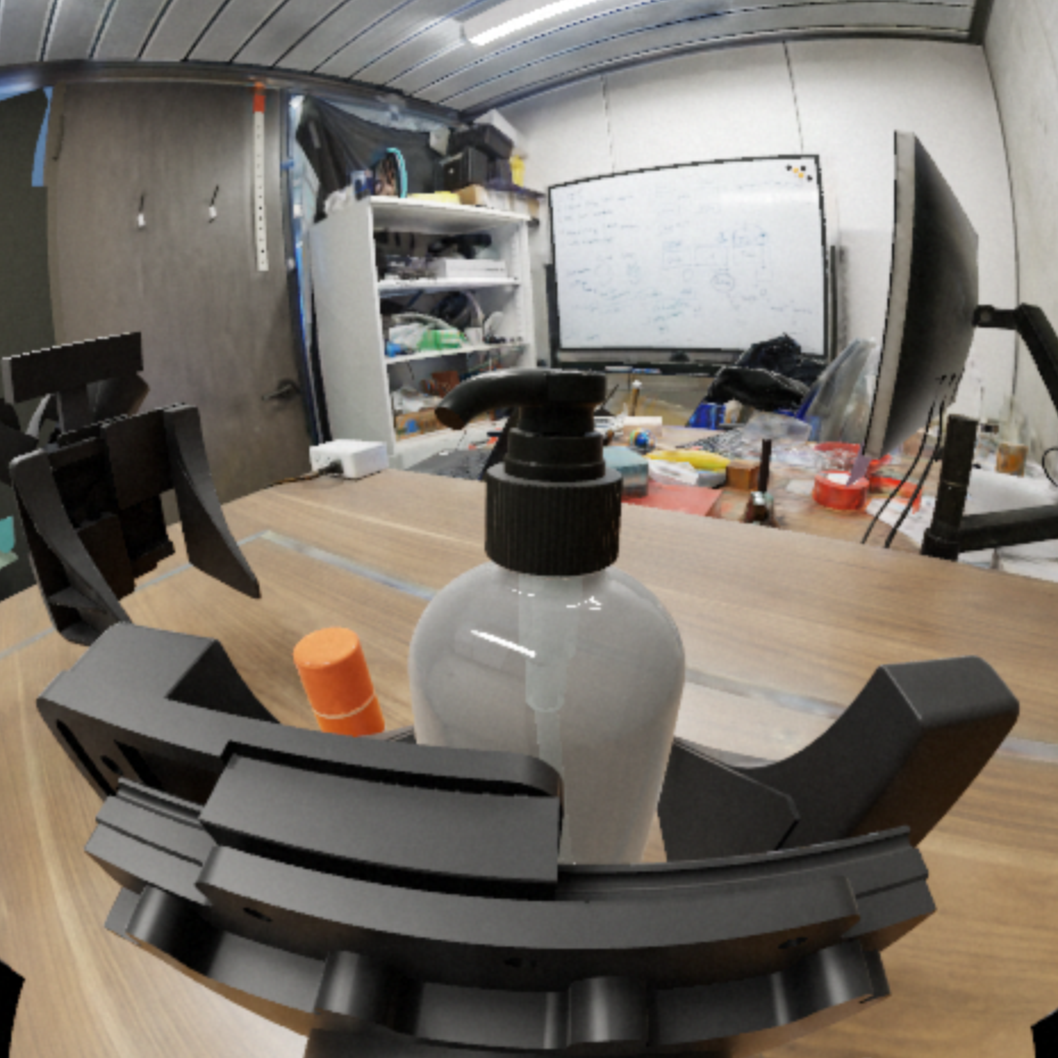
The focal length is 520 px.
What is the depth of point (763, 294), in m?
1.679
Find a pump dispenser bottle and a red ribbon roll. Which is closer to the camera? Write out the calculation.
Pump dispenser bottle: at (549, 620), depth ≈ 10.4 cm
Red ribbon roll: at (842, 497), depth ≈ 69.8 cm
Comparison: 10.4 < 69.8
Answer: pump dispenser bottle
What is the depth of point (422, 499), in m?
0.675
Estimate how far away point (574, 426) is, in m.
0.104
